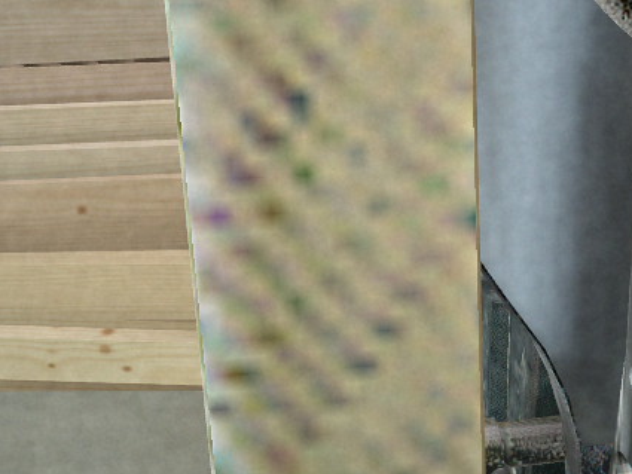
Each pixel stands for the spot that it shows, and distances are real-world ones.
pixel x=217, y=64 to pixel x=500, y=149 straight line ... 290 mm
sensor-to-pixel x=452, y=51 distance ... 105 mm
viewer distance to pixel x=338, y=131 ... 107 mm
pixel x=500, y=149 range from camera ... 385 mm
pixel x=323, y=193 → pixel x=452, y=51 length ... 18 mm
